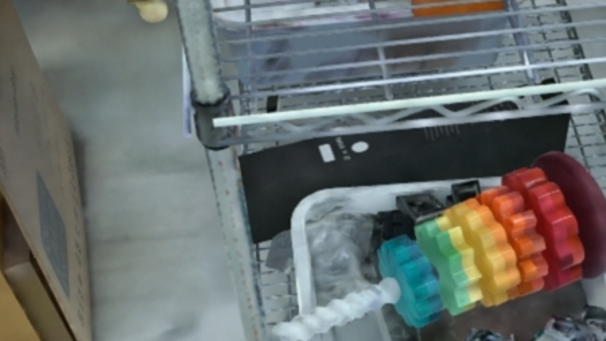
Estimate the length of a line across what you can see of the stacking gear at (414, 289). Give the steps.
Real size: about 10.0 cm
Edges: (393, 238), (428, 323)
Apparent size = sqrt((428 - 393)^2 + (323 - 238)^2) = 92 px
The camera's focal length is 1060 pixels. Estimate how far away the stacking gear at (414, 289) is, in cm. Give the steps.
Distance = focal length * real size / apparent size = 1060 * 10.0 / 92 = 115.2 cm
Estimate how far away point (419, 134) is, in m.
1.407
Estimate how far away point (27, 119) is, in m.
1.428
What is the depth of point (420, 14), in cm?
146.1
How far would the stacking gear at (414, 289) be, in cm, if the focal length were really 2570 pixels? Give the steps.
Distance = focal length * real size / apparent size = 2570 * 10.0 / 92 = 279.3 cm
